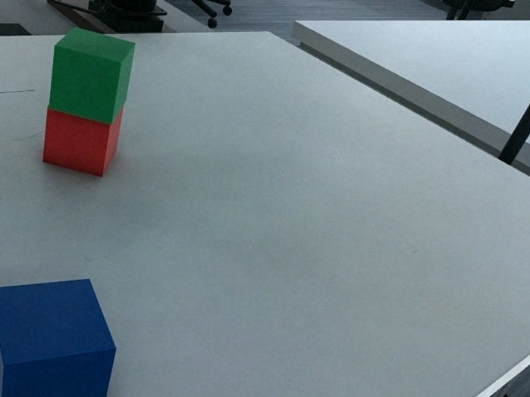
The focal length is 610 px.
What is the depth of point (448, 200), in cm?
60.5
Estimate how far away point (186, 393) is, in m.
0.331
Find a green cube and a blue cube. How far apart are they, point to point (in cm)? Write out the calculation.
Green cube: at (92, 63), depth ≈ 44.0 cm
Blue cube: at (54, 328), depth ≈ 28.2 cm
Gap in the image plane ≈ 16.4 cm
Depth gap = 44.0 - 28.2 = 15.8 cm
Total distance = sqrt(gap in the image plane^2 + depth gap^2) = sqrt(16.4^2 + 15.8^2) = 22.8 cm
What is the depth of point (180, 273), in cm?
41.6
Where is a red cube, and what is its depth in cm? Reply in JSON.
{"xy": [90, 150], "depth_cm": 48.3}
